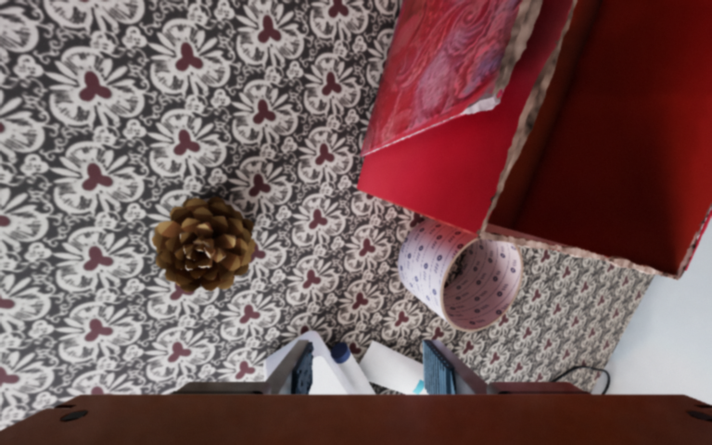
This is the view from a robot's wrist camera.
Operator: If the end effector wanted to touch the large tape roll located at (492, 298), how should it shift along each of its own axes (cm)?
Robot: The move is 10.7 cm right, 2.3 cm up and 8.1 cm forward.
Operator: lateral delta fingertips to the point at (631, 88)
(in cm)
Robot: Probably 21.1 cm right.
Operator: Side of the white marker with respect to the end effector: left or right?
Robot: Left, that's it.
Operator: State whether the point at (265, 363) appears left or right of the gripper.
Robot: For the point at (265, 363), it's left.
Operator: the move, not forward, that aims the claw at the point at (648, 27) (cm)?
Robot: 22.4 cm right and 23.6 cm up.
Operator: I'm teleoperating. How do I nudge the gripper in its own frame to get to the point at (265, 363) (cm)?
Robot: Using the gripper's own axes, the move from the fingertips to the point at (265, 363) is 7.6 cm left, 2.4 cm down and 6.6 cm forward.
